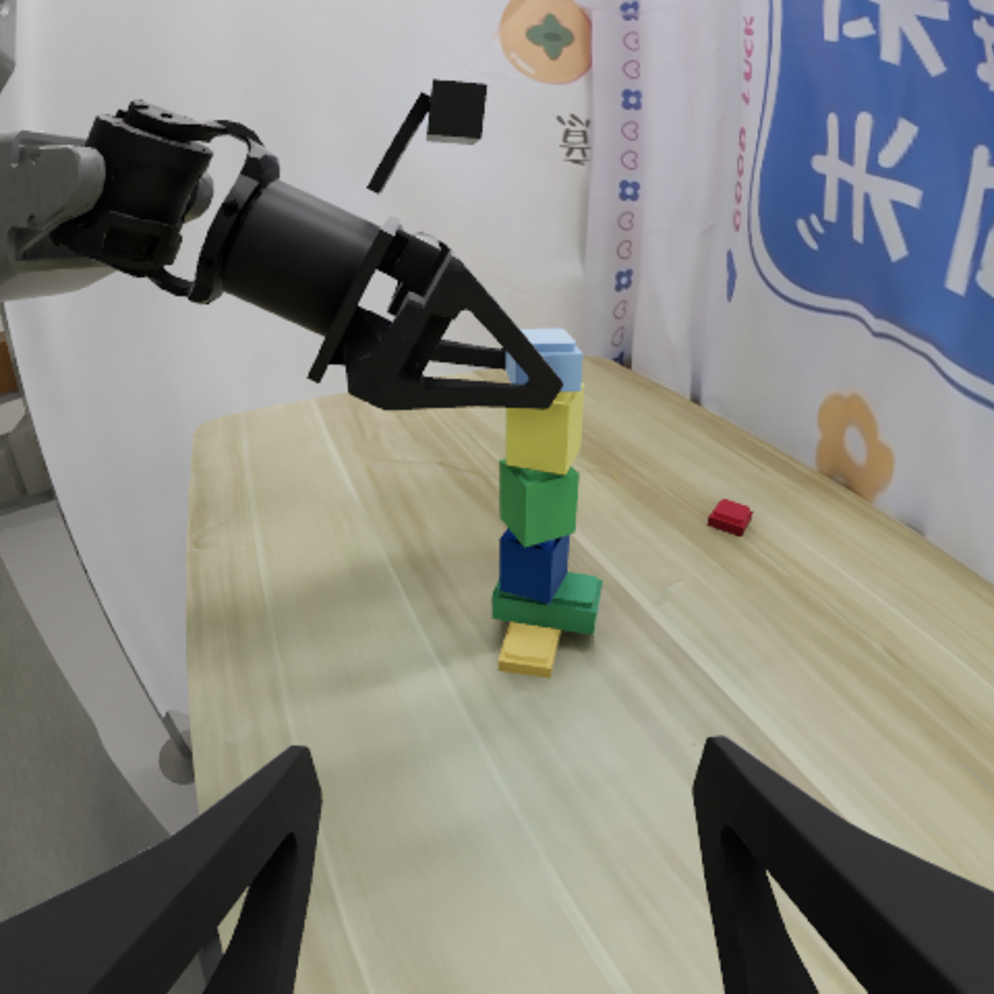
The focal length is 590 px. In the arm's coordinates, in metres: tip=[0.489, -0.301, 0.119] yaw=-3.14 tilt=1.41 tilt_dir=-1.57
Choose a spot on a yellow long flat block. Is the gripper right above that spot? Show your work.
Yellow long flat block: at (529, 647)
Spot straight below the gripper: (505, 991)
Gap right in the image ≈ 0.015 m
Gap up in the image ≈ 0.195 m
Image right, in the arm's axes = (cos(yaw), sin(yaw)) = (cos(-3.14), sin(-3.14)) = (-1.000, -0.002)
Image up, in the arm's axes = (-sin(yaw), cos(yaw)) = (0.002, -1.000)
Move = gap right · image right + gap up · image up = 0.015 · (-1.000, -0.002) + 0.195 · (0.002, -1.000) = (-0.015, -0.195) m
Goal = tip + move = (0.489, -0.301) + (-0.015, -0.195) = (0.474, -0.496) m
Length of the move = √((-0.015)² + (-0.195)²) = 0.196 m
Lined up (within 0.02 m)? 0.196 ≥ 0.02, so no
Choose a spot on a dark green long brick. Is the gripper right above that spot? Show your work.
Dark green long brick: at (580, 601)
Spot straight below the gripper: (505, 991)
Gap right in the image ≈ 0.045 m
Gap up in the image ≈ 0.209 m
Image right, in the arm's axes = (cos(yaw), sin(yaw)) = (cos(-3.14), sin(-3.14)) = (-1.000, -0.002)
Image up, in the arm's axes = (-sin(yaw), cos(yaw)) = (0.002, -1.000)
Move = gap right · image right + gap up · image up = 0.045 · (-1.000, -0.002) + 0.209 · (0.002, -1.000) = (-0.045, -0.209) m
Goal = tip + move = (0.489, -0.301) + (-0.045, -0.209) = (0.444, -0.510) m
Length of the move = √((-0.045)² + (-0.209)²) = 0.214 m
Lined up (within 0.02 m)? 0.214 ≥ 0.02, so no
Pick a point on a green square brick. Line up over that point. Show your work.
Green square brick: at (547, 506)
Spot straight below the gripper: (505, 991)
Gap right in the image ≈ 0.023 m
Gap up in the image ≈ 0.208 m
Image right, in the arm's axes = (cos(yaw), sin(yaw)) = (cos(-3.14), sin(-3.14)) = (-1.000, -0.002)
Image up, in the arm's axes = (-sin(yaw), cos(yaw)) = (0.002, -1.000)
Move = gap right · image right + gap up · image up = 0.023 · (-1.000, -0.002) + 0.208 · (0.002, -1.000) = (-0.023, -0.208) m
Goal = tip + move = (0.489, -0.301) + (-0.023, -0.208) = (0.466, -0.509) m
Length of the move = √((-0.023)² + (-0.208)²) = 0.209 m
Lined up before moving (within 0.02 m)? 0.209 ≥ 0.02, so no
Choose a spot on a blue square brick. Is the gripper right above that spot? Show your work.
Blue square brick: at (527, 572)
Spot straight below the gripper: (505, 991)
Gap right in the image ≈ 0.013 m
Gap up in the image ≈ 0.212 m
Image right, in the arm's axes = (cos(yaw), sin(yaw)) = (cos(-3.14), sin(-3.14)) = (-1.000, -0.002)
Image up, in the arm's axes = (-sin(yaw), cos(yaw)) = (0.002, -1.000)
Move = gap right · image right + gap up · image up = 0.013 · (-1.000, -0.002) + 0.212 · (0.002, -1.000) = (-0.013, -0.212) m
Goal = tip + move = (0.489, -0.301) + (-0.013, -0.212) = (0.476, -0.513) m
Length of the move = √((-0.013)² + (-0.212)²) = 0.212 m
Lined up (within 0.02 m)? 0.212 ≥ 0.02, so no
